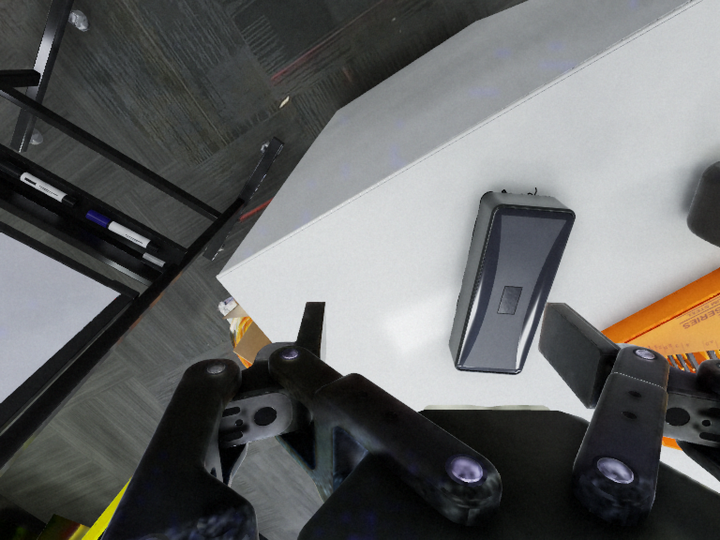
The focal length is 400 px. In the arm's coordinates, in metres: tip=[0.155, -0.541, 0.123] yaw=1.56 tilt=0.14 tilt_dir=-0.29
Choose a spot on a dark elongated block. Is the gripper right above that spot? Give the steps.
Dark elongated block: at (489, 317)
Going straight down, the gripper lands at: (408, 223)
Offset right in the image: about 0.055 m
Offset up in the image: about -0.051 m
Image right, in the arm's axes = (cos(yaw), sin(yaw)) = (cos(1.56), sin(1.56)) = (0.011, 1.000)
Image up, in the arm's axes = (-sin(yaw), cos(yaw)) = (-1.000, 0.011)
Move = offset right * image right + offset up * image up = 0.055 * (0.011, 1.000) + (-0.051) * (-1.000, 0.011) = (0.052, 0.054) m
New position = tip + move = (0.155, -0.541) + (0.052, 0.054) = (0.207, -0.487) m
Length of the move = sqrt(0.052^2 + 0.054^2) = 0.075 m
Lined up (within 0.02 m)? 0.075 >= 0.02, so no
